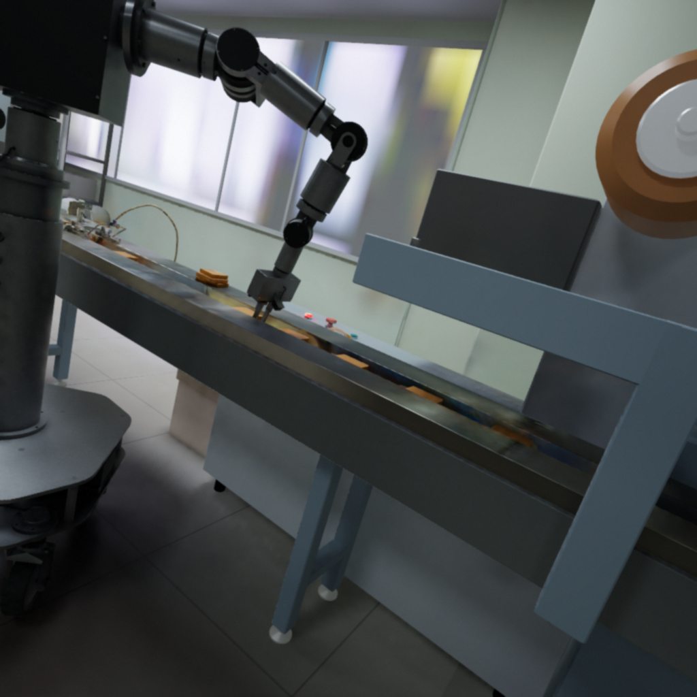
Checking: how far is the point at x=244, y=37 from my camera right now? [cm] 101.9
Checking: how far is the point at x=651, y=75 from my camera right now? [cm] 74.3
Checking: how far is the point at x=43, y=243 from my camera right now? [cm] 110.1
Checking: how far is the point at x=495, y=363 from my camera right now? [cm] 250.2
Checking: how far is the point at x=238, y=593 from my camera right now? [cm] 141.1
Checking: how far is the point at x=696, y=502 from my camera right now? [cm] 89.4
What's the camera's distance to the point at x=360, y=526? [cm] 146.5
